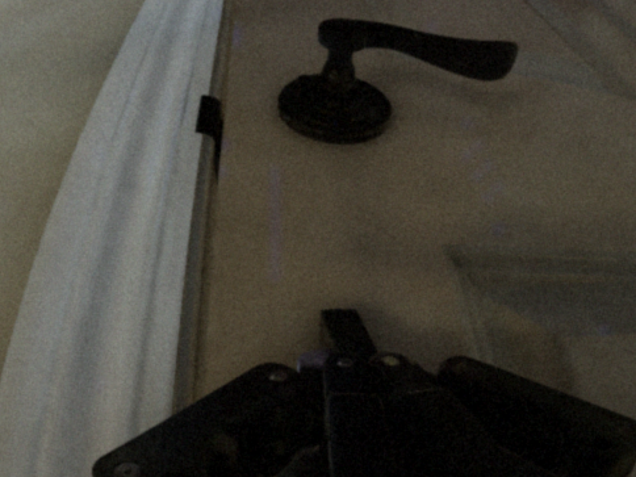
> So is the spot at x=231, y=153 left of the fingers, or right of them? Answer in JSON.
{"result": "left"}
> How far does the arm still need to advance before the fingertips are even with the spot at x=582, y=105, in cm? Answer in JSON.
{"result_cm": 15.2}
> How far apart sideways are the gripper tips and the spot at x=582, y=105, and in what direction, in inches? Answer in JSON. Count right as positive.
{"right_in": 8.5}
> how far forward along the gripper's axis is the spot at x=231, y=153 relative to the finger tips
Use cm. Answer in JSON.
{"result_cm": 9.3}
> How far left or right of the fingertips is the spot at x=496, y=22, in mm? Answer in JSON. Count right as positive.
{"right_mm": 195}
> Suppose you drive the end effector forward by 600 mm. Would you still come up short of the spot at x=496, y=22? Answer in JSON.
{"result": false}
